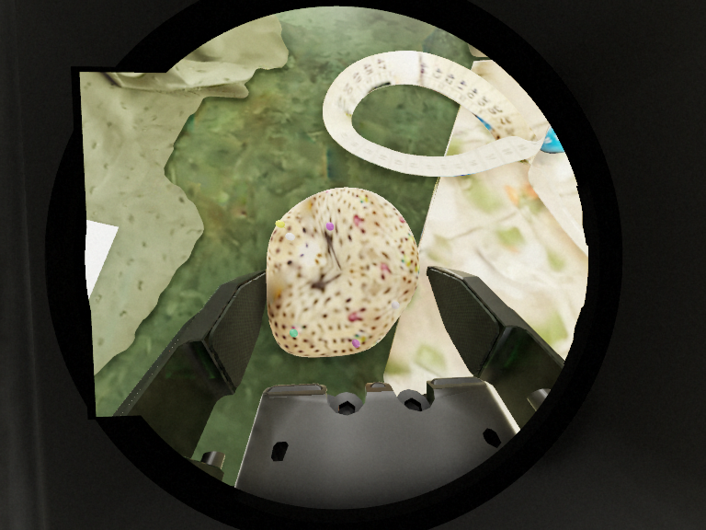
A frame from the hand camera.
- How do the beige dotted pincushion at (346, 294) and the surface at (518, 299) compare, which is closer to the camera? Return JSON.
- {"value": "beige dotted pincushion at (346, 294)"}
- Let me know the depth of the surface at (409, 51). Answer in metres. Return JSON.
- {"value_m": 0.145}
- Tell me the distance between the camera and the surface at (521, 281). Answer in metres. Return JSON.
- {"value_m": 0.127}
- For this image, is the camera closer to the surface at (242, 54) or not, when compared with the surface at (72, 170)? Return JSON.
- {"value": false}
